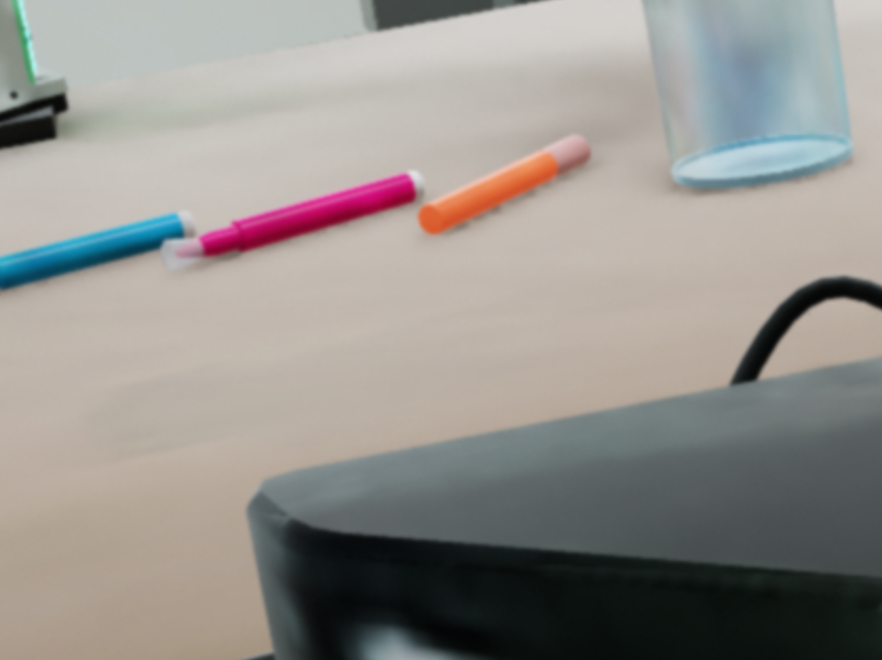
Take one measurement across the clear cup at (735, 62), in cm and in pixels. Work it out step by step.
Real size ~ 8.2 cm
Edges: (654, 74), (839, 48)
Apparent size = sqrt((839 - 654)**2 + (74 - 48)**2) = 187 px
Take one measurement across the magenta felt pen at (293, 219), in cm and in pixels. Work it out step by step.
Real size ~ 13.1 cm
Edges: (162, 258), (424, 182)
Apparent size = sqrt((424 - 162)**2 + (258 - 182)**2) = 273 px
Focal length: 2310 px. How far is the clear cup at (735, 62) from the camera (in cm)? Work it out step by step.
Distance = focal length * real size / apparent size = 2310 * 8.2 / 187 = 101.3 cm
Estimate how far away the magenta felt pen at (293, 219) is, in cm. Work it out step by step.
Distance = focal length * real size / apparent size = 2310 * 13.1 / 273 = 110.8 cm
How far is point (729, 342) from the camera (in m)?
0.774
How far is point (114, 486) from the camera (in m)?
0.726
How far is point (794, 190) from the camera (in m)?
0.982
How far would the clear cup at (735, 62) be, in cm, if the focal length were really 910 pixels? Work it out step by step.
Distance = focal length * real size / apparent size = 910 * 8.2 / 187 = 39.9 cm
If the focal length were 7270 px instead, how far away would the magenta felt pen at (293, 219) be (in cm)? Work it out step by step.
Distance = focal length * real size / apparent size = 7270 * 13.1 / 273 = 348.9 cm
